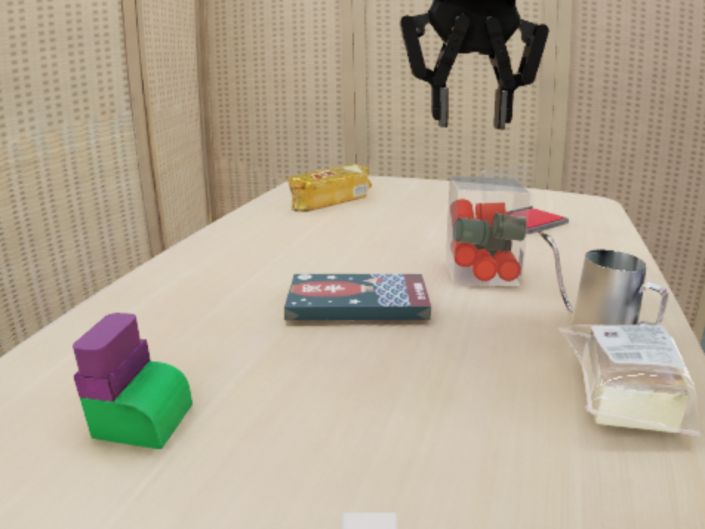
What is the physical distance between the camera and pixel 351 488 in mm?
353

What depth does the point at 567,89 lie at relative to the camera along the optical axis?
1387 millimetres

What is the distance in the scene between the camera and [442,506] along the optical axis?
33.5 centimetres

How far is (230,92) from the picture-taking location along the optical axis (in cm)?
168.7

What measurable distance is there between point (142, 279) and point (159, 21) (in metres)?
0.885

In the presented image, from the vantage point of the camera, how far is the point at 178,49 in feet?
4.834

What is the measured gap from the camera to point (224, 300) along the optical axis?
643 millimetres

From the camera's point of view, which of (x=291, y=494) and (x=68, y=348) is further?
(x=68, y=348)

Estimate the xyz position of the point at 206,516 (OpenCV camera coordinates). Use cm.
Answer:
(-9.1, 15.4, 32.7)

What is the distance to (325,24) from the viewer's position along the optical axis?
1520 millimetres

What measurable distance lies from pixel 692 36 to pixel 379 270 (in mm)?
1151

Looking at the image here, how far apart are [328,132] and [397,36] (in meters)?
0.338

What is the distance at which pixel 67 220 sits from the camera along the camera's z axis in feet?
3.670

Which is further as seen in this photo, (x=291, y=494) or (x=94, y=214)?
(x=94, y=214)

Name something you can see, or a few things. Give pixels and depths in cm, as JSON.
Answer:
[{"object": "green toy block", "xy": [162, 390], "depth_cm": 40.7}, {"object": "bread", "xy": [643, 387], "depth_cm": 38.3}, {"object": "gold biscuit packet", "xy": [331, 187], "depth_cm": 101.0}, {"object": "purple toy block", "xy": [95, 354], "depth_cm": 37.1}, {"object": "silver metal container", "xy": [600, 292], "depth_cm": 51.7}]

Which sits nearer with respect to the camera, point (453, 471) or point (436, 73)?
point (453, 471)

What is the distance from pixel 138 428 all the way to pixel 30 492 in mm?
93

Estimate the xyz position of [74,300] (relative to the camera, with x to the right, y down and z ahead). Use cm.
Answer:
(-60.3, 6.4, 116.4)
